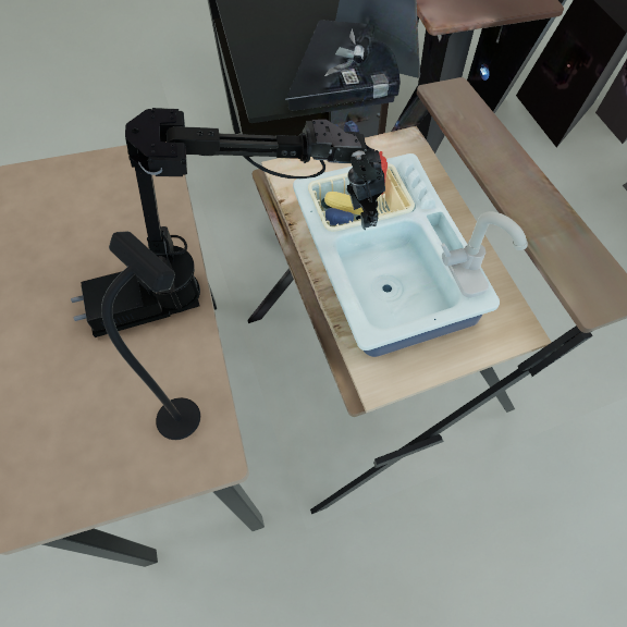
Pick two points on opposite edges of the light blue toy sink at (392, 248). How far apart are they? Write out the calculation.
Physical size ≈ 31.6 cm
Edge pixels: (326, 271), (501, 213)
Size in the image = √((501 − 326)² + (271 − 213)²) = 184 px
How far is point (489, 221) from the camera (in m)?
0.816
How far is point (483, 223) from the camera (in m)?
0.828
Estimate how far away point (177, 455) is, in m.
0.847
